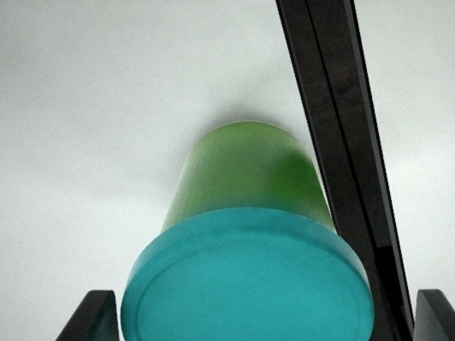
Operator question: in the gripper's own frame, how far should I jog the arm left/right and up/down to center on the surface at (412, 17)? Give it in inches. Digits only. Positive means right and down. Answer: (1.9, -3.3)
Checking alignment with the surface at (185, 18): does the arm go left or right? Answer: left
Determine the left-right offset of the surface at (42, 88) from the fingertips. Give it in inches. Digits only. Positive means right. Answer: -3.2
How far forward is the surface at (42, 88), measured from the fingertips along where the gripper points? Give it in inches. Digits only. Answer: 1.8
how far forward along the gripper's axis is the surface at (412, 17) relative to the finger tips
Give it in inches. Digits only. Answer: 1.3
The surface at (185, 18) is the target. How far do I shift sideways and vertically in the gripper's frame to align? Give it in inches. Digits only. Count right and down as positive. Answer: (-1.1, -3.2)
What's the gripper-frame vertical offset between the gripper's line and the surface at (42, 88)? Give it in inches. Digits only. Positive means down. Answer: -2.3
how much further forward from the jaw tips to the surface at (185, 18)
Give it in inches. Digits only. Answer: 1.5
